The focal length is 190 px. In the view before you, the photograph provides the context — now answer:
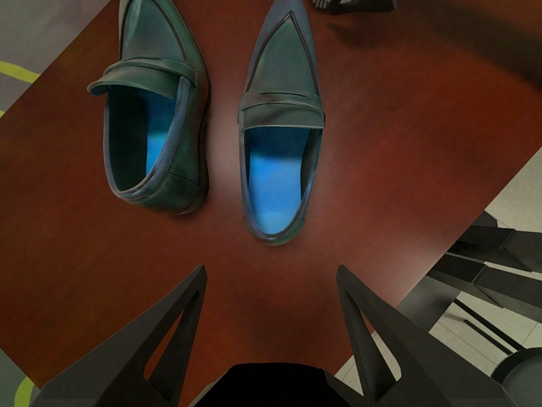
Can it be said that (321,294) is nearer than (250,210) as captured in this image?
No

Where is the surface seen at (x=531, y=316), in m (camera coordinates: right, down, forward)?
(0.456, 0.198, 0.334)

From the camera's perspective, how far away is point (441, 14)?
0.269m

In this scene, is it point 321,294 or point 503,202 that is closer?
point 321,294

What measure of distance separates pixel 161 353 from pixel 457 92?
546 millimetres

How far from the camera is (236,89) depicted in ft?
0.896

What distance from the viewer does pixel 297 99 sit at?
186 millimetres

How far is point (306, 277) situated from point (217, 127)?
0.244m

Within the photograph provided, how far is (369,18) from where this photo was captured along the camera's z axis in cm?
27.2

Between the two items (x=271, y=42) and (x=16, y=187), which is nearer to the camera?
(x=271, y=42)

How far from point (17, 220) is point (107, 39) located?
0.293m

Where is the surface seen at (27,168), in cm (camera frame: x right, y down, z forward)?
(-35.3, -5.1, 27.7)

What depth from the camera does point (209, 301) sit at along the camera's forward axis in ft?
0.866

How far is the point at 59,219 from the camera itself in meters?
0.273

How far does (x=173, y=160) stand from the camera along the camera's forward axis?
183 millimetres

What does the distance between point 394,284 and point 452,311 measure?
1.122 metres

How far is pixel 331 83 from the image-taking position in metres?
0.270
